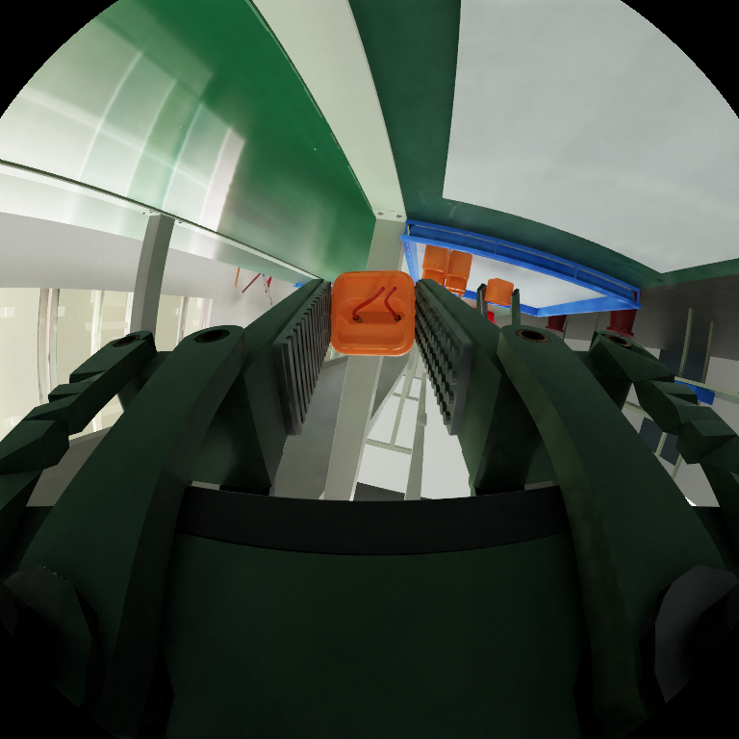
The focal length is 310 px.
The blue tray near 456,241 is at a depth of 353 millimeters.
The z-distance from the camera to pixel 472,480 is 53 millimeters.
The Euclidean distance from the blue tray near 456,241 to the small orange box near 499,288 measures 96 millimeters.
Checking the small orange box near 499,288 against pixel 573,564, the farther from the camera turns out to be the small orange box near 499,288.
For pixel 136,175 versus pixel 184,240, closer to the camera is pixel 136,175.
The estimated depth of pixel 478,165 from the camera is 186 millimeters.
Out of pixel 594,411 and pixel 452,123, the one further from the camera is pixel 452,123.
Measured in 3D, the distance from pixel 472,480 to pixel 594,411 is 33 millimeters.
